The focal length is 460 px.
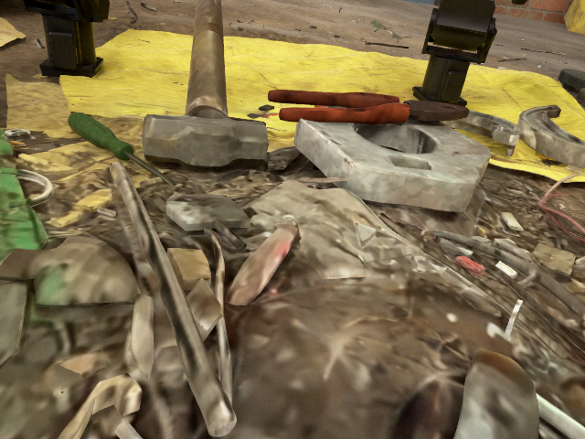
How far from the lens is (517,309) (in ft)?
0.83

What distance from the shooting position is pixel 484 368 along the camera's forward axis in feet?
0.66

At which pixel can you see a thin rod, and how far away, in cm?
[183,315], 20.0 cm

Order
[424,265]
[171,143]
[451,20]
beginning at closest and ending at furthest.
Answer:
[424,265]
[171,143]
[451,20]

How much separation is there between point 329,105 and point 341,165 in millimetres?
116

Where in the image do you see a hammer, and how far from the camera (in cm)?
(191,146), 39.3 cm

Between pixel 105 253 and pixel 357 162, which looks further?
pixel 357 162

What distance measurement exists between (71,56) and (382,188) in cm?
44.0

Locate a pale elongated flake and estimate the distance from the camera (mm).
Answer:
(142,323), 217 mm

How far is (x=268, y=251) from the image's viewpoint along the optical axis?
25.2 cm

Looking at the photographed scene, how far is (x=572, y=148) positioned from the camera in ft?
1.68

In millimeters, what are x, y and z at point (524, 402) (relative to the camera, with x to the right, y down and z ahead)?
(94, 74, 186)

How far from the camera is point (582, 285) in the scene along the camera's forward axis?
32.5 cm

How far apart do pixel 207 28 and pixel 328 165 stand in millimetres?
242

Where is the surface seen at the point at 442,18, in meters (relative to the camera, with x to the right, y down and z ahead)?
(0.197, -0.263, 0.602)

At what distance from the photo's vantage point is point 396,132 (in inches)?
17.25

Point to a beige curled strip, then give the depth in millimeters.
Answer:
[126,403], 187 millimeters

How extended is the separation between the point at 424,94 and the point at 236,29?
47.9 centimetres

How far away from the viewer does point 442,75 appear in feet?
2.15

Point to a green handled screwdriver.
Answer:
[101,141]

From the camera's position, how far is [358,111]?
40.3 centimetres

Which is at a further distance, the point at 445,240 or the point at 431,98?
the point at 431,98
